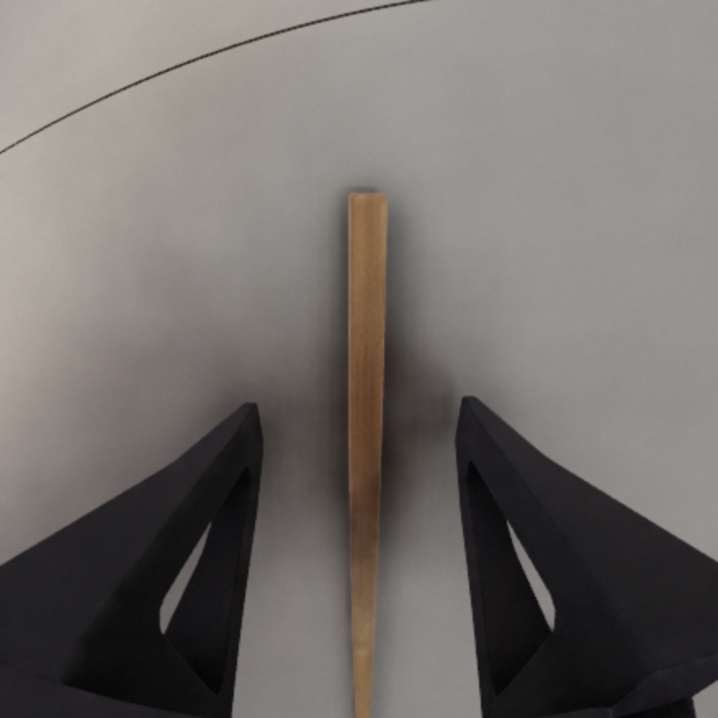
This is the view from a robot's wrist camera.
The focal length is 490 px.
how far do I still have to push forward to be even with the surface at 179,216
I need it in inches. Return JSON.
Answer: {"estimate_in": 0.7}
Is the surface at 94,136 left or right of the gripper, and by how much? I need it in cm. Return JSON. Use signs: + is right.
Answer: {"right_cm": -6.2}
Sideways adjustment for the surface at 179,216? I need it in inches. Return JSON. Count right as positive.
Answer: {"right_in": -1.6}
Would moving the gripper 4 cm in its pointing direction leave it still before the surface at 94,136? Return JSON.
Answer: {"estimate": false}
